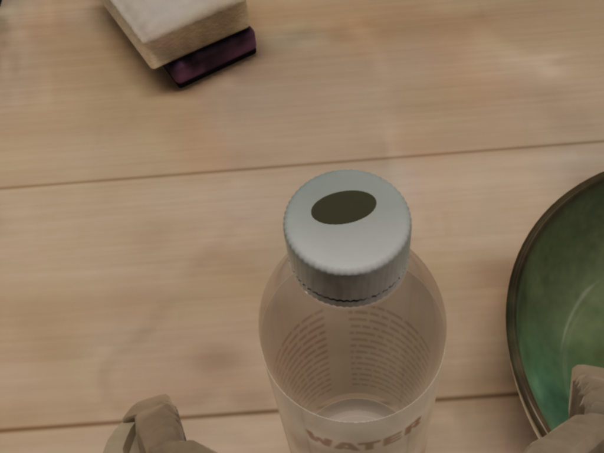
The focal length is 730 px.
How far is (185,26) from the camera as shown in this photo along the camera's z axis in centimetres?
46.4

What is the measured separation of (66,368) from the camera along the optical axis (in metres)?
0.387

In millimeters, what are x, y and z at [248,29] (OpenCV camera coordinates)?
(-36, -133, 493)

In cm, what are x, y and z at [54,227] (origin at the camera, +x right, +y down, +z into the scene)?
(-14.8, 0.1, 43.8)

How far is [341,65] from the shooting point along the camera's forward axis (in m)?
0.500

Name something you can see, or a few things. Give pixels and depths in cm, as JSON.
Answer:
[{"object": "dark purple rectangular block", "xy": [228, 49], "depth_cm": 49.2}]

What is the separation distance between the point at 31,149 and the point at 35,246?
7.7cm

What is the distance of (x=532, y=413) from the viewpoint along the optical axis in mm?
293

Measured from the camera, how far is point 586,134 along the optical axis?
1.487 ft

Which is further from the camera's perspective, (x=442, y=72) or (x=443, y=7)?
(x=443, y=7)

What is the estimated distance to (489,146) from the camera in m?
0.453

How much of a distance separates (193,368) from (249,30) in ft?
0.770

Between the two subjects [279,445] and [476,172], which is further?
[476,172]

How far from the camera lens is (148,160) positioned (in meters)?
0.463

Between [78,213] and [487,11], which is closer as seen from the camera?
[78,213]

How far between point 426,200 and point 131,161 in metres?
0.186

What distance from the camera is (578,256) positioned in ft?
1.229

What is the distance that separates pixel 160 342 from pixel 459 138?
0.722 ft
